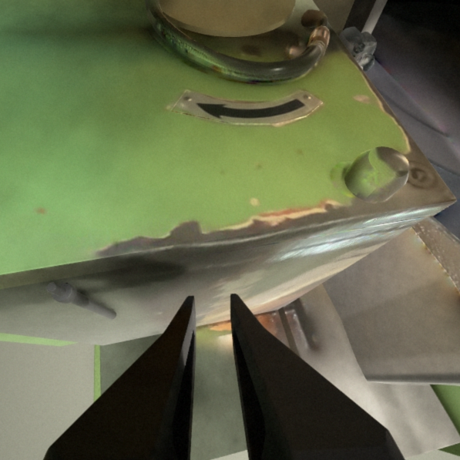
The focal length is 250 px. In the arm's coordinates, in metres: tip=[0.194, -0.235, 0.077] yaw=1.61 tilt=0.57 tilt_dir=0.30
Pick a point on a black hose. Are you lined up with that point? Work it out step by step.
Black hose: at (305, 61)
Where the gripper would land: (204, 266)
Error right in the picture ≈ 0.075 m
Error up in the picture ≈ 0.044 m
Picture right, in the arm's axes = (cos(yaw), sin(yaw)) = (cos(1.61), sin(1.61)) = (-0.039, 0.999)
Picture up, in the arm's axes = (-sin(yaw), cos(yaw)) = (-0.999, -0.039)
Move = error right · picture right + error up · picture up = 0.075 · (-0.039, 0.999) + 0.044 · (-0.999, -0.039) = (-0.047, 0.073) m
Target = tip + move = (0.194, -0.235) + (-0.047, 0.073) = (0.147, -0.162) m
Distance to move = √((-0.047)² + 0.073²) = 0.087 m
Lined up (within 0.02 m)? 0.087 ≥ 0.02, so no
